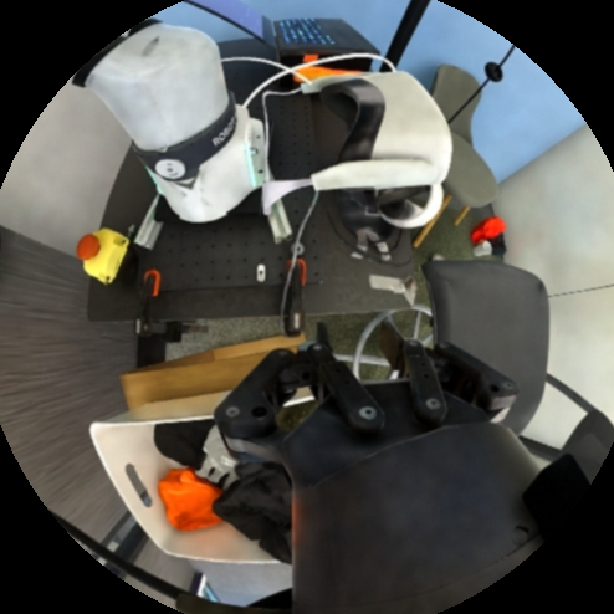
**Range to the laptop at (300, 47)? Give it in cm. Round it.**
25 centimeters

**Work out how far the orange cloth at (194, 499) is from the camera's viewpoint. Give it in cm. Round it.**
29 centimeters

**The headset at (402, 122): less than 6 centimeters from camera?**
nope

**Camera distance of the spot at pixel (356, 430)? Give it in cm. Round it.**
7 centimeters

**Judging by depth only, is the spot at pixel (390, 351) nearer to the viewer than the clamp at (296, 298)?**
yep

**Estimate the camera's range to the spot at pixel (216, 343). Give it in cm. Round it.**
103 centimeters

